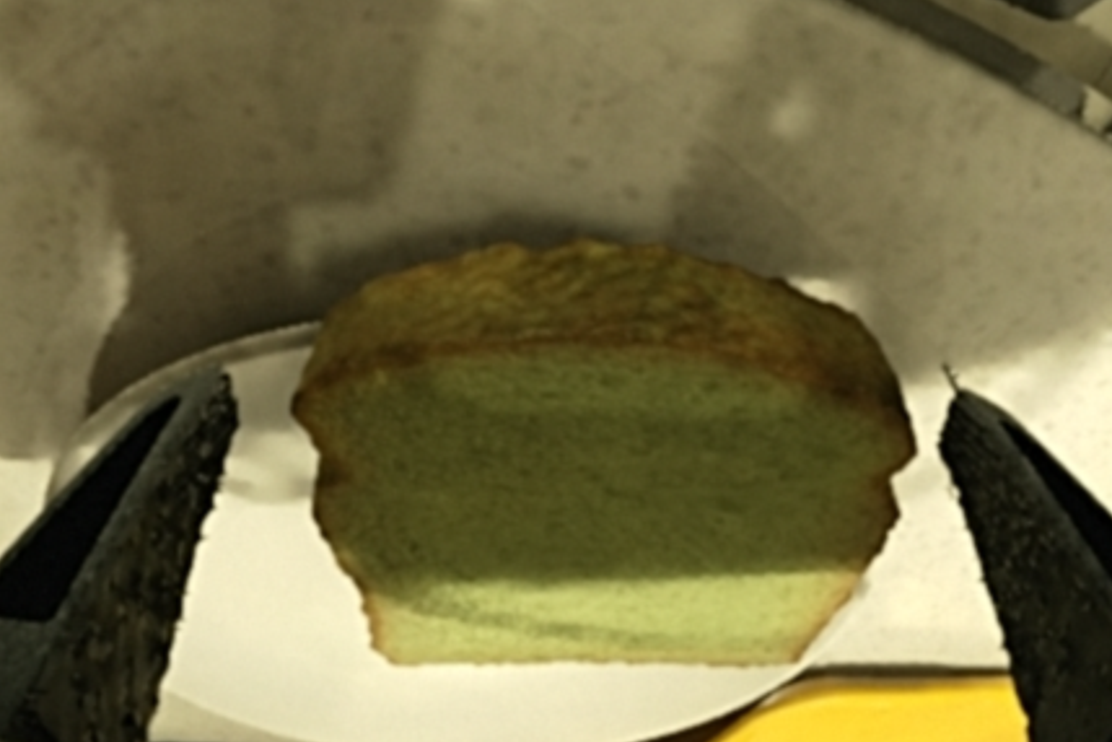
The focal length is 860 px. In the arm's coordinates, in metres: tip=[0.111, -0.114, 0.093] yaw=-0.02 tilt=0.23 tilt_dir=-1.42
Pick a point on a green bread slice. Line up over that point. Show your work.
Green bread slice: at (530, 502)
Where the gripper would land: (591, 347)
Offset right in the picture ~ -0.009 m
Offset up in the picture ~ -0.022 m
Picture right, in the arm's axes = (cos(yaw), sin(yaw)) = (cos(-0.02), sin(-0.02)) = (1.000, -0.020)
Picture up, in the arm's axes = (-sin(yaw), cos(yaw)) = (0.020, 1.000)
Move = offset right * picture right + offset up * picture up = -0.009 * (1.000, -0.020) + (-0.022) * (0.020, 1.000) = (-0.009, -0.022) m
New position = tip + move = (0.111, -0.114) + (-0.009, -0.022) = (0.102, -0.136) m
Length of the move = sqrt((-0.009)**2 + (-0.022)**2) = 0.024 m
Lined up before moving (within 0.02 m)? 0.024 >= 0.02, so no
